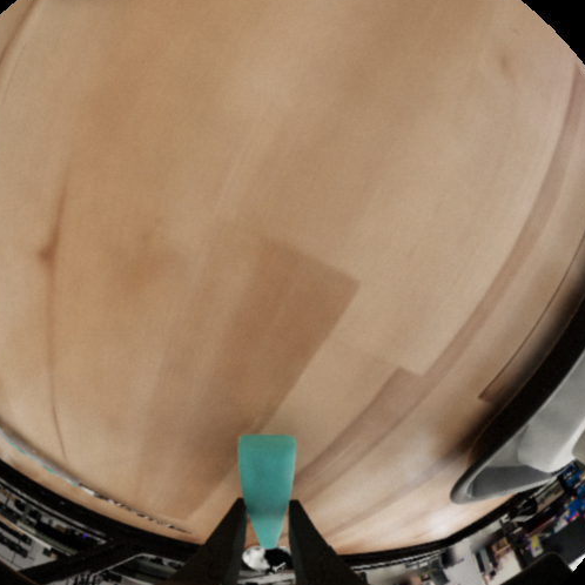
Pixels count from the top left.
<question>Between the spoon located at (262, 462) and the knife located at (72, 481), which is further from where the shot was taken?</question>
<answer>the knife</answer>
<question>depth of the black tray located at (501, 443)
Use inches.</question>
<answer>around 3 inches</answer>
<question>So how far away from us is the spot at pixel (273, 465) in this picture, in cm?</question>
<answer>around 7 centimetres</answer>
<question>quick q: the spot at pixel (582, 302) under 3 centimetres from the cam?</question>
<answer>no</answer>
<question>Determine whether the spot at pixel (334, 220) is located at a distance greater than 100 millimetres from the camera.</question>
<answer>no</answer>
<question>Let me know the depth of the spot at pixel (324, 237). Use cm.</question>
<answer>around 7 centimetres</answer>
